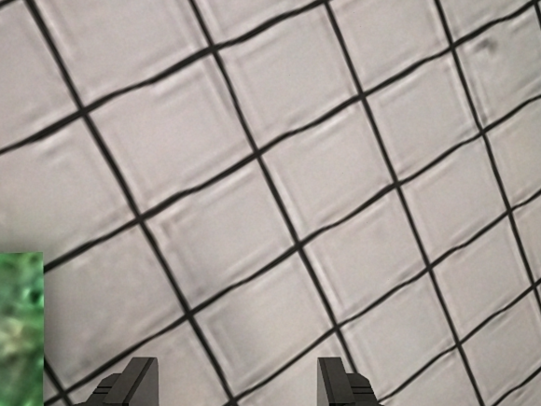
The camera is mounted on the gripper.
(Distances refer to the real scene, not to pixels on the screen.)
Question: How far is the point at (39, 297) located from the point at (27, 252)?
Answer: 0.014 m

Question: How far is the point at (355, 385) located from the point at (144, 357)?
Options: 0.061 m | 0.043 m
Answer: 0.061 m

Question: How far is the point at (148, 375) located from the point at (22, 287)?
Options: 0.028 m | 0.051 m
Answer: 0.051 m

